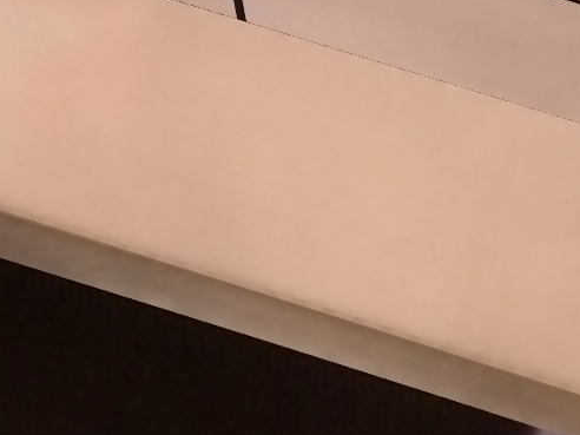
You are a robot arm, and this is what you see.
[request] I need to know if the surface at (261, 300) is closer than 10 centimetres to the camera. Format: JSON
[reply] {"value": false}
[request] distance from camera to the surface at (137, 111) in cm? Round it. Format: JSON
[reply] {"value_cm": 19}
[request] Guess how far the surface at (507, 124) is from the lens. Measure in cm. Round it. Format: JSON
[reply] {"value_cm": 18}
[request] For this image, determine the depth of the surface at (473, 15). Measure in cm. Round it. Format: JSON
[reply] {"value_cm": 17}
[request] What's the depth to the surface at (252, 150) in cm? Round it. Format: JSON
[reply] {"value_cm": 18}
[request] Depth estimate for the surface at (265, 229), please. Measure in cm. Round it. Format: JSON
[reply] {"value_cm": 18}
